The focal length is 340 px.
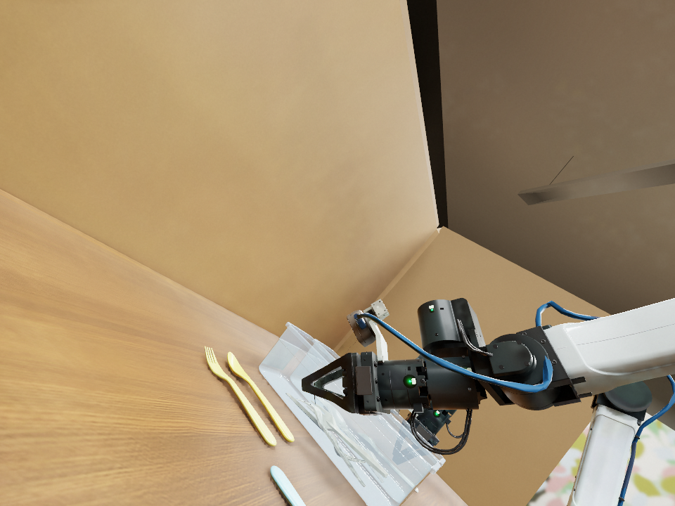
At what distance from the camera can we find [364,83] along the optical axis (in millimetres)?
776

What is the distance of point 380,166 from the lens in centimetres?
99.0

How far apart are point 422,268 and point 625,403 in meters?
0.873

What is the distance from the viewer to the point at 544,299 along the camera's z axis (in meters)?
1.323

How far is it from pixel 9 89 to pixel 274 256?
0.579m

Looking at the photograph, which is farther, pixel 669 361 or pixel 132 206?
pixel 132 206

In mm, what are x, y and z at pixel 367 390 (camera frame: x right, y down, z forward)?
(30, 154, 394)

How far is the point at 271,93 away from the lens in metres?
0.617

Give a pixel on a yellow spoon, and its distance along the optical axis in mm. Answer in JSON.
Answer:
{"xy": [275, 415], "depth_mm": 455}

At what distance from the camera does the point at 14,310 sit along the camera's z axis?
0.239 meters

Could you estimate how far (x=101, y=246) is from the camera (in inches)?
20.04

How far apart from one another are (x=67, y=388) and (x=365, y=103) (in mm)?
779

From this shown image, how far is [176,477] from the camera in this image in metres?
0.235

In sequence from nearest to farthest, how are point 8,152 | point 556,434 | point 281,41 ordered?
point 8,152 → point 281,41 → point 556,434

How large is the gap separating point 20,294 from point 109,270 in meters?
0.198

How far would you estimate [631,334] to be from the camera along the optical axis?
34.5 centimetres

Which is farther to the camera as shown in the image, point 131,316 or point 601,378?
point 131,316

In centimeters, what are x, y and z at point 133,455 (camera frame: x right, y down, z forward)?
(-14.0, 13.8, 22.0)
